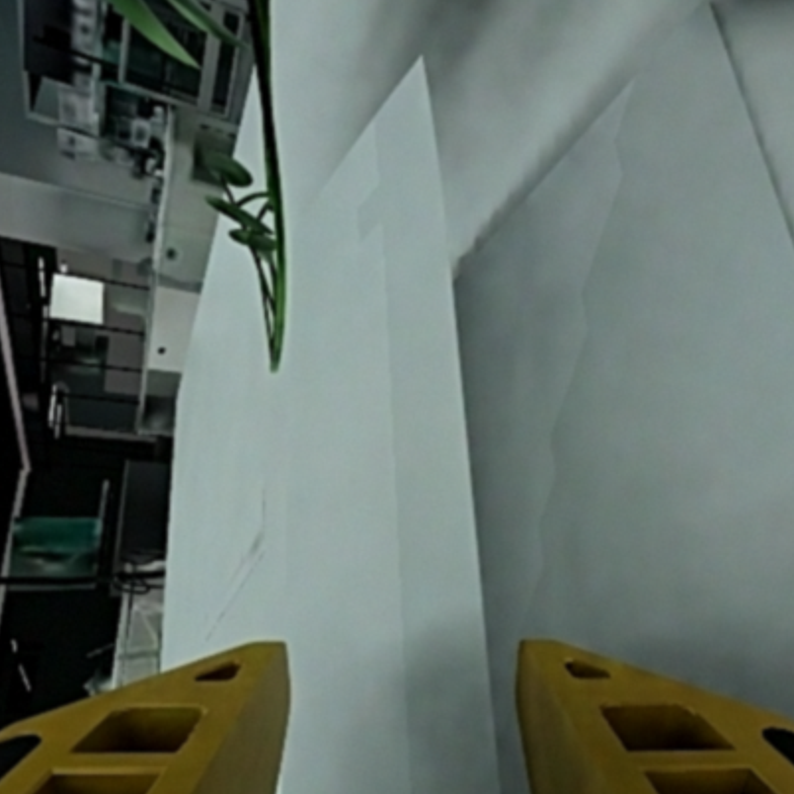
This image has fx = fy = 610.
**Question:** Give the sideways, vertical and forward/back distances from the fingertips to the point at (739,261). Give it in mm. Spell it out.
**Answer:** Sixty-four millimetres right; fifty-five millimetres up; forty-five millimetres forward

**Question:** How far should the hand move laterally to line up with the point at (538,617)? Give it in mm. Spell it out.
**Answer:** Thirty-five millimetres right

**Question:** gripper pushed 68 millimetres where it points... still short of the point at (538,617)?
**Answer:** Nope

